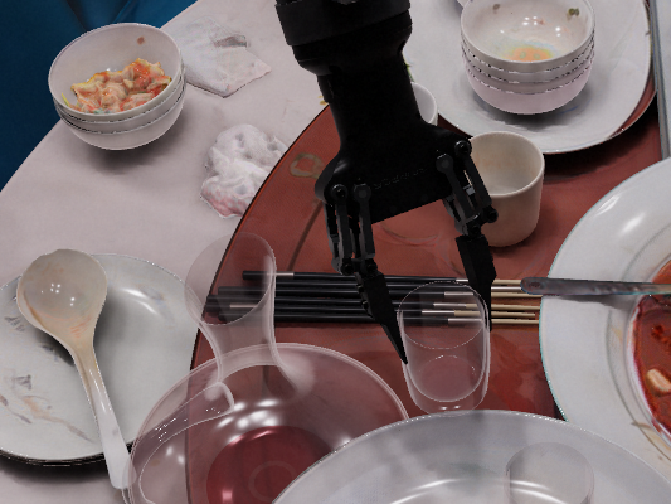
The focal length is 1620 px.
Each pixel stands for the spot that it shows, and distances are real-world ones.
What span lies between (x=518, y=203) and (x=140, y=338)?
323 millimetres

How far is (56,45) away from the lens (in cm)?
185.9

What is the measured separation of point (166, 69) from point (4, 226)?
0.206 m

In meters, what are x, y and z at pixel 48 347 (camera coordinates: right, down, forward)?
(-0.233, 0.077, 1.315)

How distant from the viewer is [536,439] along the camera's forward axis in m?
1.047

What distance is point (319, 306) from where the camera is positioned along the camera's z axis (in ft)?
4.156

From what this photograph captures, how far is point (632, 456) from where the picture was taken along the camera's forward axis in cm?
101.9

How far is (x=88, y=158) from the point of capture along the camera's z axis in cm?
148.9

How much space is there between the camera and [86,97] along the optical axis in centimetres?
147.9

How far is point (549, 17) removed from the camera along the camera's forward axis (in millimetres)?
1389

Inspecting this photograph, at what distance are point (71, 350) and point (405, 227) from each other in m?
0.287

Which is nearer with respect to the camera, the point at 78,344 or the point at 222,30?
the point at 78,344

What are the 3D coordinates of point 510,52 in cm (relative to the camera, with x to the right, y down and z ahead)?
(14.9, -17.0, 137.7)

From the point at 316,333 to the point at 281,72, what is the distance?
369 millimetres

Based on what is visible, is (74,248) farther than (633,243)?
Yes

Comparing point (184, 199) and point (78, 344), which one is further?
point (184, 199)

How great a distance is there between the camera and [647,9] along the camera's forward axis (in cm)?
142.8
